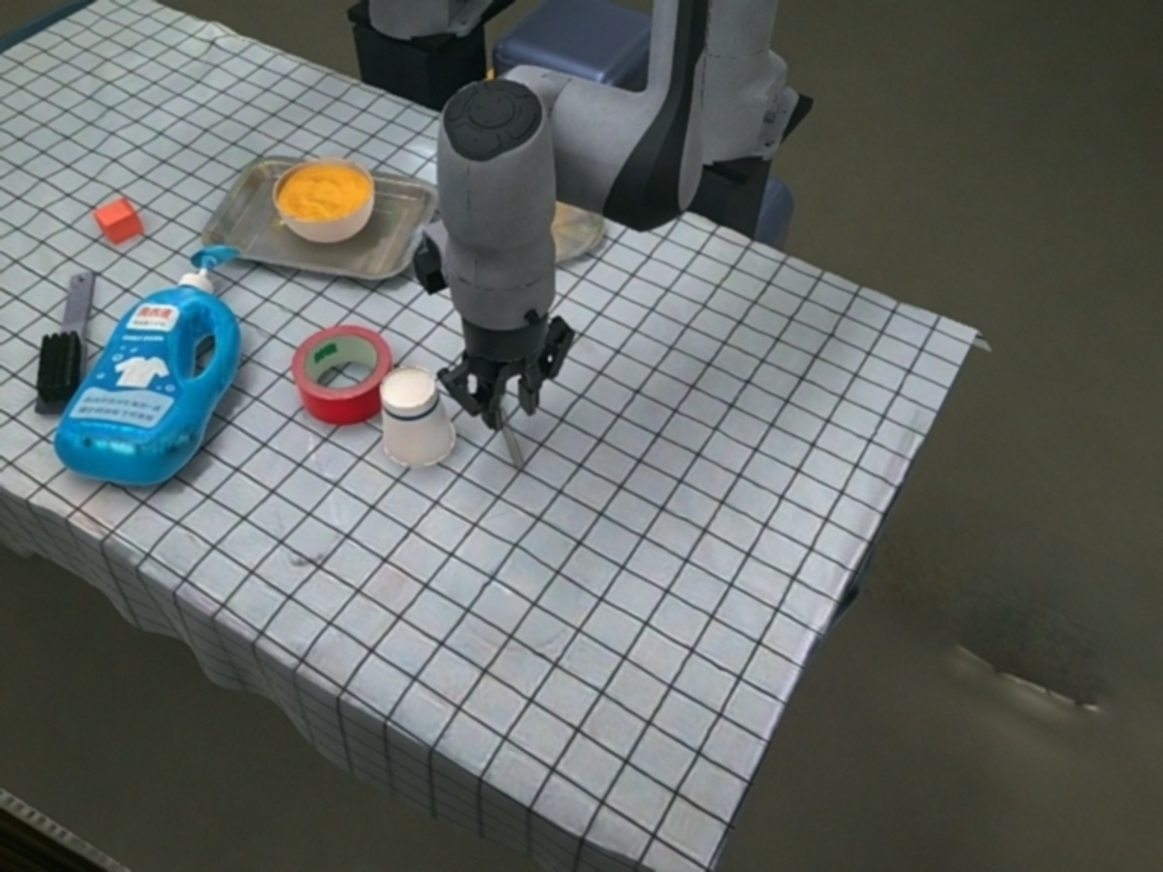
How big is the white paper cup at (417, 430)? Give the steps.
Real span ≈ 10.1 cm
Opposite edges: (416, 366), (419, 467)
Apparent span = √((419 − 416)² + (467 − 366)²) = 101 px
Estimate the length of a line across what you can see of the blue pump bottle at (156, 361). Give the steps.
Real span ≈ 13.2 cm
Opposite edges: (112, 334), (219, 400)
Apparent span = √((219 − 112)² + (400 − 334)²) = 126 px
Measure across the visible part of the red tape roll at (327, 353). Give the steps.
Real span ≈ 10.6 cm
Opposite edges: (329, 328), (361, 422)
Apparent span = √((361 − 329)² + (422 − 328)²) = 99 px
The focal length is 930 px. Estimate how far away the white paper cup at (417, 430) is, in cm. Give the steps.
Depth = focal length × real span / apparent span = 930 × 10.1 / 101 = 93.0 cm
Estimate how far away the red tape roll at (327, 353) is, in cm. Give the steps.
Depth = focal length × real span / apparent span = 930 × 10.6 / 99 = 99.6 cm
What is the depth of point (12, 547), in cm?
162.6
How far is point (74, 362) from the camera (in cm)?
94.9
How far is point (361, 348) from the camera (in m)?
0.972
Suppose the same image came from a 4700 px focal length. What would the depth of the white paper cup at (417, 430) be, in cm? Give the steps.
Depth = focal length × real span / apparent span = 4700 × 10.1 / 101 = 470.0 cm
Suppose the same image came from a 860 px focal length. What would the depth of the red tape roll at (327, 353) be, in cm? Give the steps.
Depth = focal length × real span / apparent span = 860 × 10.6 / 99 = 92.1 cm
